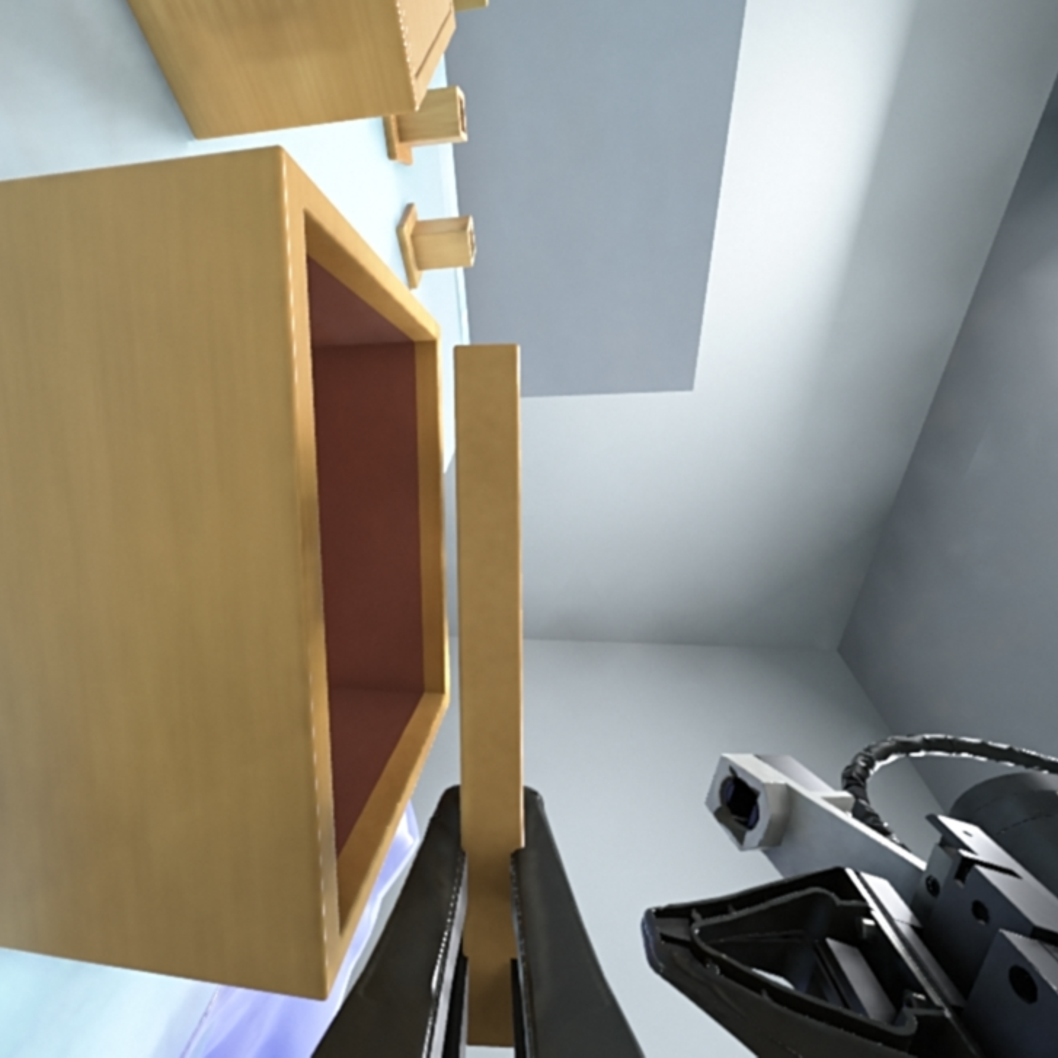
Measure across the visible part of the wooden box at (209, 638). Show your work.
Physical size ≈ 15.9 cm
Endpoints: (148, 161), (254, 990)
Apparent size = sqrt((254 - 148)^2 + (990 - 161)^2) = 836 px
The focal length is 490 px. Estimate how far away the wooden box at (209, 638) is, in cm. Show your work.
Distance from the camera = focal length * physical size / apparent size = 490 * 15.9 / 836 = 9.3 cm
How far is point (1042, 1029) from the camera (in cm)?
11.0
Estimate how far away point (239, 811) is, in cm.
9.5
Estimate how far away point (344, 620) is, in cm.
20.9
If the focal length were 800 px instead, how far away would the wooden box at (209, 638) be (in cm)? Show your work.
Distance from the camera = focal length * physical size / apparent size = 800 * 15.9 / 836 = 15.2 cm
